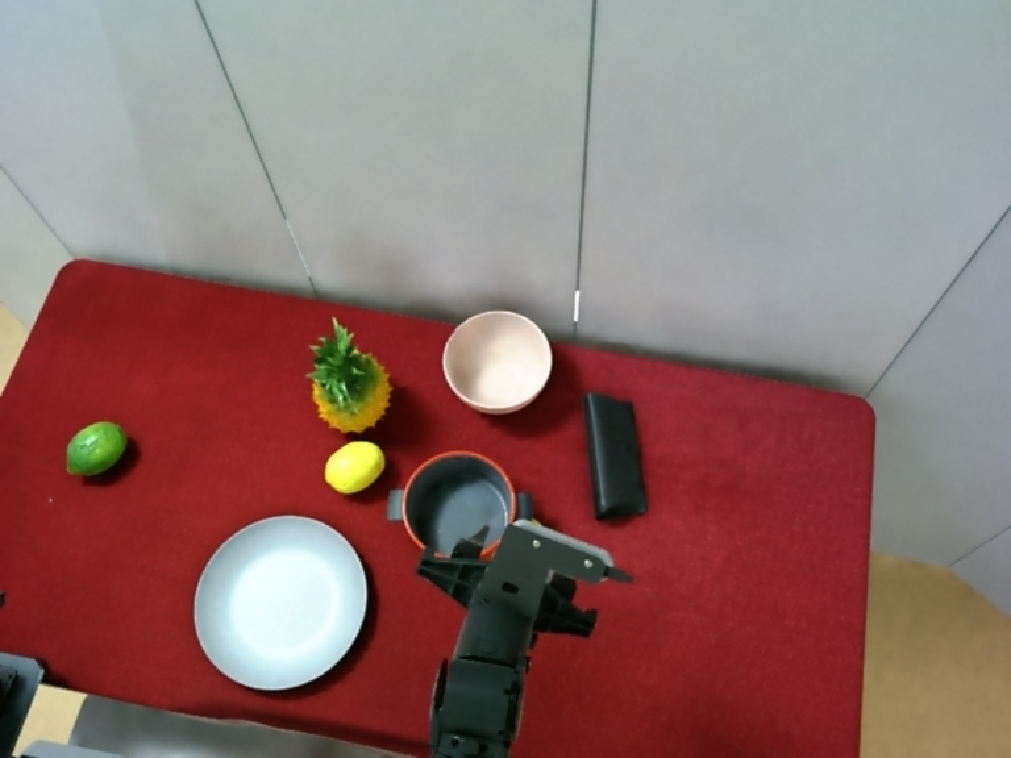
From end to end, how long is the black case near (611, 475), in metres? Number only. 0.17
How wide should I open the fingers to get around the yellow lemon, in metres? Number only. 0.08
How wide is the light grey plate near (254, 600), in metres? Number only. 0.22
Check whether the width of the pink bowl is under 0.3 m. yes
What is the distance between the camera and the light grey plate near (254, 600), in metres? Number only. 1.25
